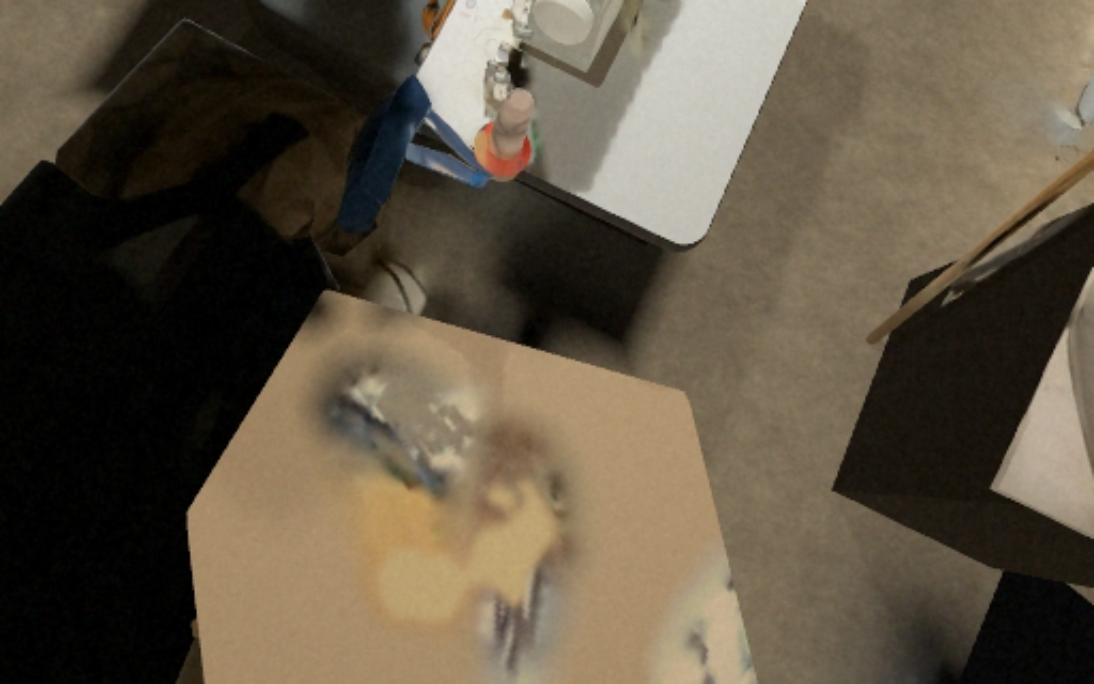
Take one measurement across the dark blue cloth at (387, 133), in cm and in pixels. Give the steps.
Real size ≈ 26.3 cm
Endpoints: (341, 230), (416, 75)
Size in the image = √((416 − 341)² + (230 − 75)²) = 172 px
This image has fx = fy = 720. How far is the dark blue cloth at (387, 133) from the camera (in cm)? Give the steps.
Depth = focal length × real size / size in the image = 720 × 26.3 / 172 = 110.1 cm
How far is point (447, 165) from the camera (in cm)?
105.0
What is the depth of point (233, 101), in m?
1.482
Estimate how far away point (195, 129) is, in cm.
144.1
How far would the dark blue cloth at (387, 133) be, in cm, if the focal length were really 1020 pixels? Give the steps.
Depth = focal length × real size / size in the image = 1020 × 26.3 / 172 = 156.0 cm
